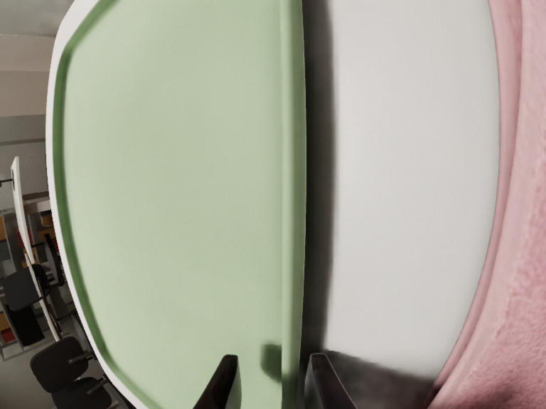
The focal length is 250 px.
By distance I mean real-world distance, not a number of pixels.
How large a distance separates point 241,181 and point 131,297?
12.9 centimetres

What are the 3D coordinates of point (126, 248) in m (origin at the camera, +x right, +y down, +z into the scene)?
(-0.089, 0.027, 0.136)

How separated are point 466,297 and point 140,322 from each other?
0.19m

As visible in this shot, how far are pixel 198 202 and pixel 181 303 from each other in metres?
0.06

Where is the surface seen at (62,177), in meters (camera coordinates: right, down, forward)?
(-0.211, -0.027, 0.193)

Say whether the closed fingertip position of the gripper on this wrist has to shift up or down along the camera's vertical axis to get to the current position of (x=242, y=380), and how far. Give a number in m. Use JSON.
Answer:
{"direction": "down", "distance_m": 0.026}

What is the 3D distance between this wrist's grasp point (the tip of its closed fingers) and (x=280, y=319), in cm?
2.1

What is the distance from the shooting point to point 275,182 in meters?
0.08

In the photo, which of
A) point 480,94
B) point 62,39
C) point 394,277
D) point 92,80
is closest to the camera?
point 480,94

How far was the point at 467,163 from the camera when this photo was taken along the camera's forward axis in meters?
0.05

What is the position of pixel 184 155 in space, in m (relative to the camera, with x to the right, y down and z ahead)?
(-0.035, -0.019, 0.095)

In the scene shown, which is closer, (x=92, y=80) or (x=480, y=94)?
(x=480, y=94)

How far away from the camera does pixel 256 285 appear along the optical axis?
3.46 inches

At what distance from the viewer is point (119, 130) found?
0.12 meters

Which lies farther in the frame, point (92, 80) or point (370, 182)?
point (92, 80)

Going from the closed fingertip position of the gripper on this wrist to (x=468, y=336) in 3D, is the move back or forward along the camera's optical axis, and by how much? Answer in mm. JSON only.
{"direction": "back", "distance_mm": 32}

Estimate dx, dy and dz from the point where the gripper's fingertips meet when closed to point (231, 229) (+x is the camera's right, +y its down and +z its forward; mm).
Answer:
(-15, -53, 6)

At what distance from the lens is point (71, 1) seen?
18.6cm

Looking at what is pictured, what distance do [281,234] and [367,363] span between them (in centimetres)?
5.6

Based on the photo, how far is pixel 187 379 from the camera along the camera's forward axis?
0.14 metres

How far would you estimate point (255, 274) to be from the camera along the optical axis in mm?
87

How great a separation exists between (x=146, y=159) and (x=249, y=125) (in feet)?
0.20

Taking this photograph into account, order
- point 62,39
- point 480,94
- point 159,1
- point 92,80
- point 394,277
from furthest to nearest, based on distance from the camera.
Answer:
point 62,39, point 92,80, point 159,1, point 394,277, point 480,94

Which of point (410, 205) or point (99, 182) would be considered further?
point (99, 182)

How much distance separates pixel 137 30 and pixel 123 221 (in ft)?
0.36

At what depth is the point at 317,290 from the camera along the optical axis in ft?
0.26

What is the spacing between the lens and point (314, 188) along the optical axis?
74mm
